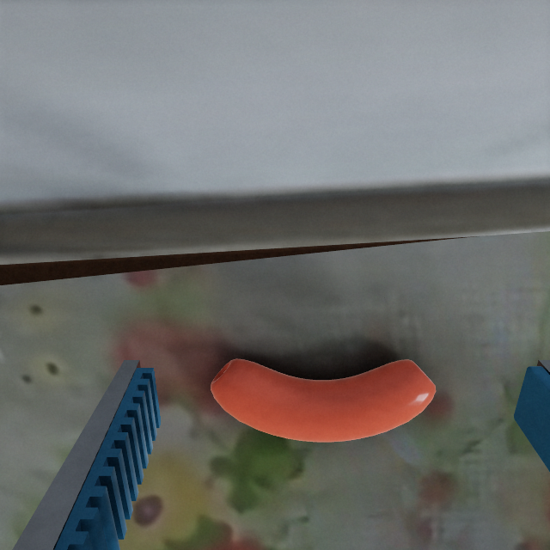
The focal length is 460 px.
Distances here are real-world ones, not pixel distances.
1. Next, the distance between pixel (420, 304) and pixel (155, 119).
105 millimeters
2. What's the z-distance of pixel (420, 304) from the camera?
150 millimeters
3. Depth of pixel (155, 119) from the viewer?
81 millimeters
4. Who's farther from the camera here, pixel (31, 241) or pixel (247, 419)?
pixel (31, 241)
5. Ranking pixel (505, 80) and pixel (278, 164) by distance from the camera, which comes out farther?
pixel (278, 164)
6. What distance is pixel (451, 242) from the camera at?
146 millimeters
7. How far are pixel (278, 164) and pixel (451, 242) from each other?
64 millimeters
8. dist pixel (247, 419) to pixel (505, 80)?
109 millimeters
